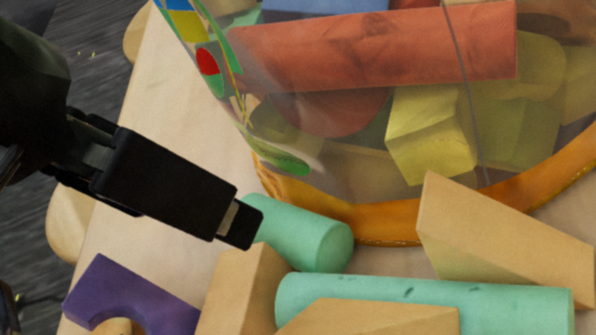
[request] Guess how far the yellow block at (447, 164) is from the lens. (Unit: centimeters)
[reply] approximately 32.9 cm
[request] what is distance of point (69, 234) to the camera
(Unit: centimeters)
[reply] approximately 102.9 cm
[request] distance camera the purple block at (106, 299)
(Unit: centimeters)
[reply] approximately 35.5 cm
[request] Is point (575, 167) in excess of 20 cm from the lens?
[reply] yes
